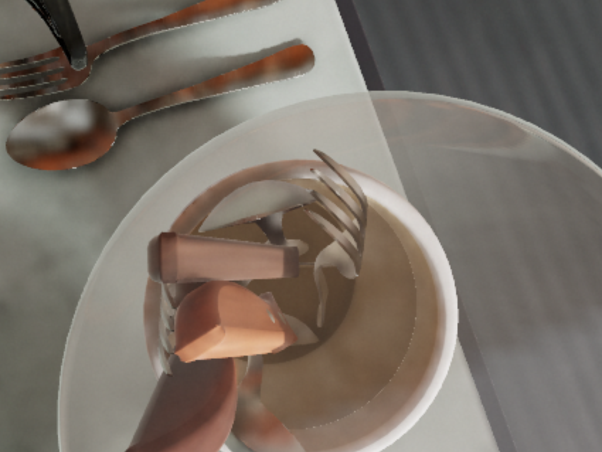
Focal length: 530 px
distance from camera to the metal spoon located at column 82, row 139 (millimeters):
305
camera range to the surface at column 385, row 60 (millimeters):
655
depth of the surface at column 428, row 50 (millimeters):
663
camera range to the surface at column 417, row 0 (millimeters):
661
the surface at column 408, row 82 vs the surface at column 133, row 40 nearer:
surface at column 133, row 40
the surface at column 495, row 55 distance to camera (millimeters):
675
distance from camera to the surface at column 589, row 24 (millimeters):
692
